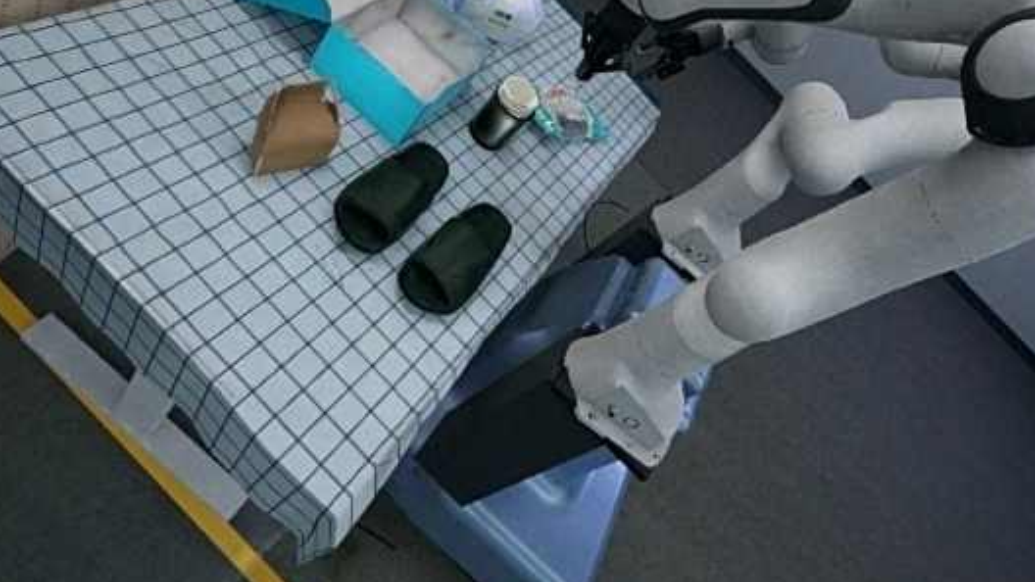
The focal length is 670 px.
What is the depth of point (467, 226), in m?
0.978
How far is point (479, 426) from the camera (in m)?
1.168
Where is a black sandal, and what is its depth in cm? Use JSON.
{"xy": [396, 187], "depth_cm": 96.2}
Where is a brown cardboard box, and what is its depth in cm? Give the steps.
Pixel: (277, 144)
Opposite edges: (255, 133), (339, 121)
Apparent size = √((339 − 255)² + (133 − 121)²) = 85 px
Physical size ≈ 11.6 cm
Distance from the camera = focal length × physical size / apparent size = 670 × 11.6 / 85 = 91.4 cm
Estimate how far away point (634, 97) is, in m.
1.663
